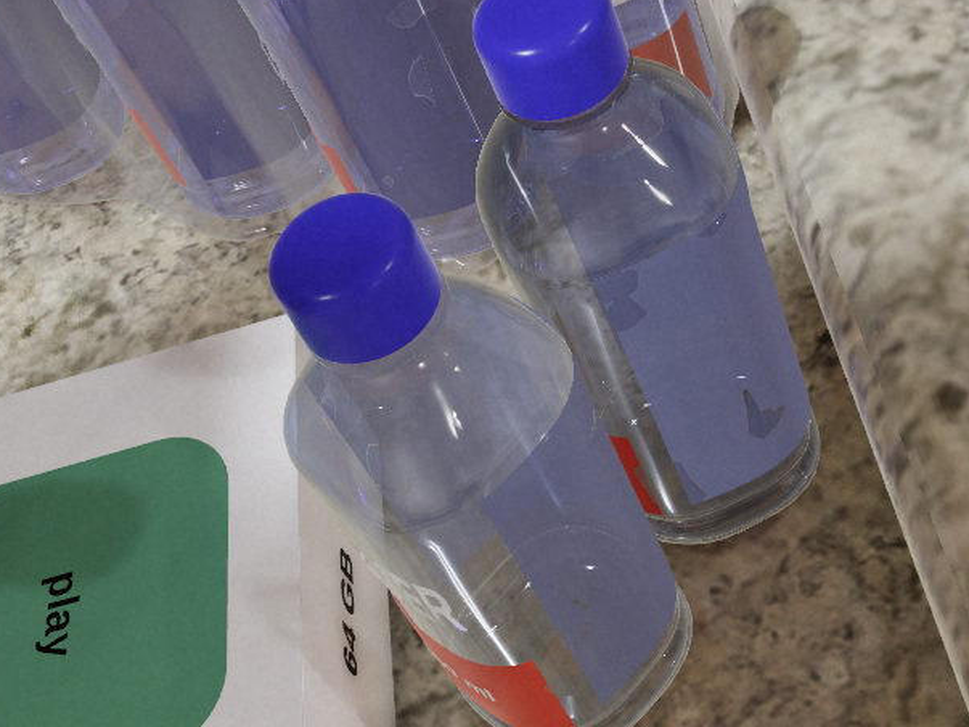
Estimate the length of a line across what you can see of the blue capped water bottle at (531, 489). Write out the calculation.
Physical span ≈ 6.3 cm
Opposite edges: (390, 592), (608, 434)
Apparent span = sqrt((608 - 390)^2 + (592 - 434)^2) = 269 px
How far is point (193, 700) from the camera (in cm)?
42.1
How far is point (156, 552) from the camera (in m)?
0.453
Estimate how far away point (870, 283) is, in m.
0.377
